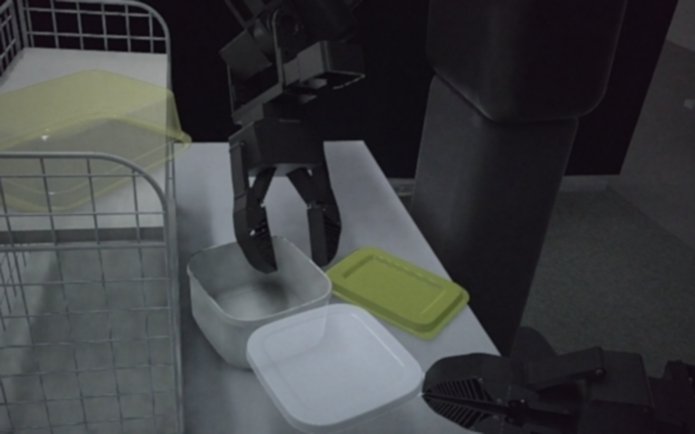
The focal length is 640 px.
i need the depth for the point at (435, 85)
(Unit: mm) 839 mm.
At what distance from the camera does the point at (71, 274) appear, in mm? 656 mm.
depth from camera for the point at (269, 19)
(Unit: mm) 626 mm.
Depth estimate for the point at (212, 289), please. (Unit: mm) 665 mm.
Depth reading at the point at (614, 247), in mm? 2143 mm.
